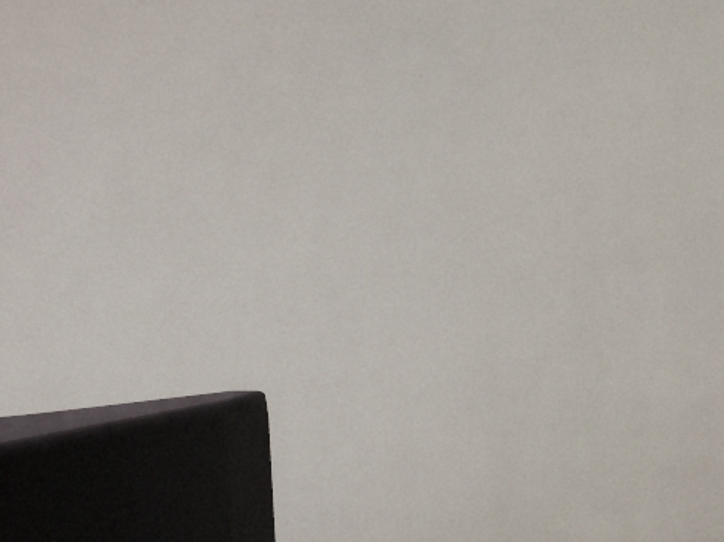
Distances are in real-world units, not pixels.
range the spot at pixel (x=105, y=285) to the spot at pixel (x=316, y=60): 0.047 m
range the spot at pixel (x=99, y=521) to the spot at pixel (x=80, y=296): 0.176 m
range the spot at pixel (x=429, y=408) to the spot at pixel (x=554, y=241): 0.030 m
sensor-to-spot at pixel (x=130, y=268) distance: 0.241 m
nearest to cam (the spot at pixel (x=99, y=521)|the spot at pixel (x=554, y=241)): the spot at pixel (x=99, y=521)
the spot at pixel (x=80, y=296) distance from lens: 0.243 m
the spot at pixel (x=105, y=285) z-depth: 0.242 m
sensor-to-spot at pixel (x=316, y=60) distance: 0.241 m
